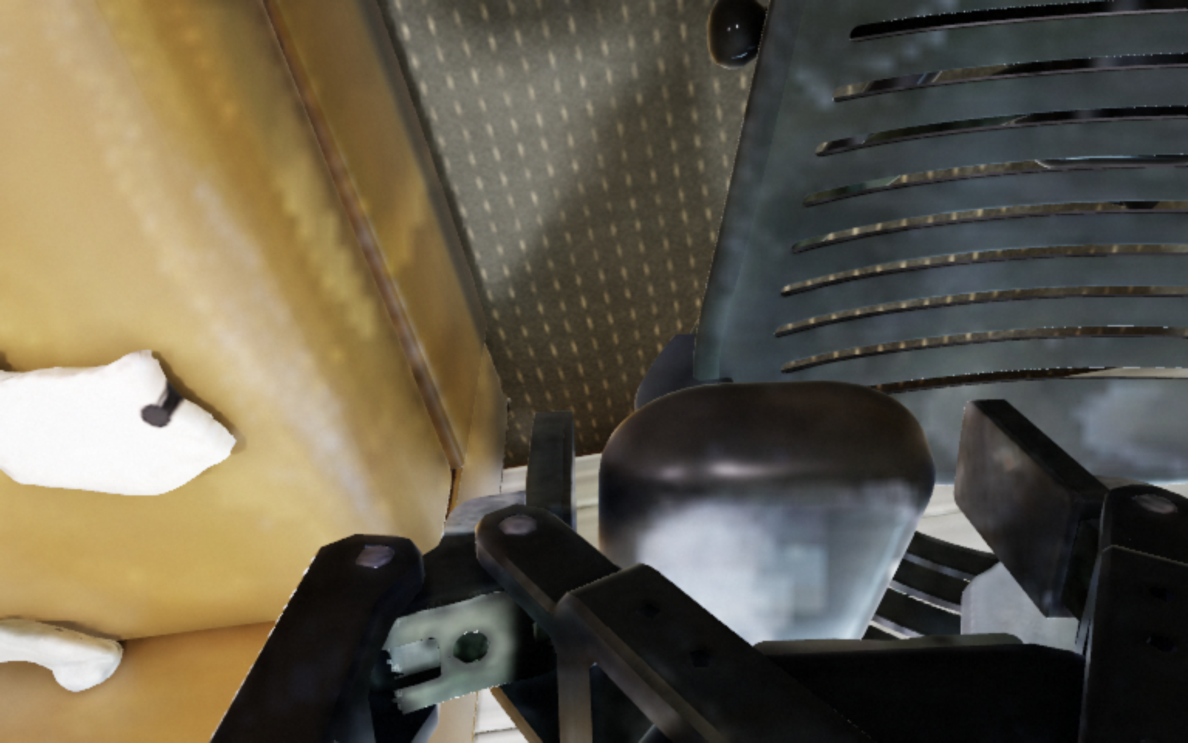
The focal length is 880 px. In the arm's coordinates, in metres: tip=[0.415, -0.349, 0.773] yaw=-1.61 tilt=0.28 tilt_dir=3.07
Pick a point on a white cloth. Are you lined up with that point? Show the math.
White cloth: at (44, 410)
Going straight down, the gripper lands: above the picture
Error right in the picture ~ -0.320 m
Error up in the picture ~ -0.178 m
Picture right, in the arm's axes = (cos(yaw), sin(yaw)) = (cos(-1.61), sin(-1.61)) = (-0.039, -0.999)
Picture up, in the arm's axes = (-sin(yaw), cos(yaw)) = (0.999, -0.039)
Move = error right * picture right + error up * picture up = -0.320 * (-0.039, -0.999) + (-0.178) * (0.999, -0.039) = (-0.165, 0.327) m
New position = tip + move = (0.415, -0.349) + (-0.165, 0.327) = (0.250, -0.022) m
Distance to move = sqrt((-0.165)**2 + 0.327**2) = 0.366 m
Lined up (within 0.02 m)? 0.366 >= 0.02, so no
